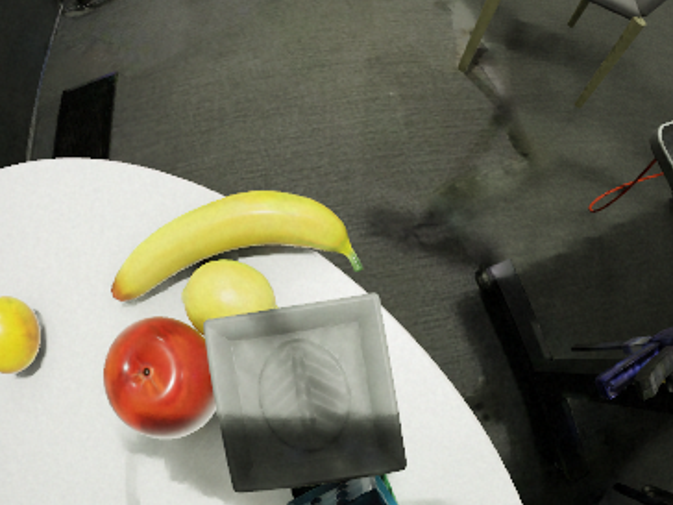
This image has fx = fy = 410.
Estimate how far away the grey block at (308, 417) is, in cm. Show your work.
True span ~ 5.4 cm
Edge pixels: (290, 305), (319, 484)
Apparent span = sqrt((319 - 290)**2 + (484 - 305)**2) = 181 px
Distance from the camera = focal length * true span / apparent span = 410 * 5.4 / 181 = 12.2 cm
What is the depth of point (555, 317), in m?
1.03
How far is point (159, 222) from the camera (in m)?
0.29
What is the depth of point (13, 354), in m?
0.24
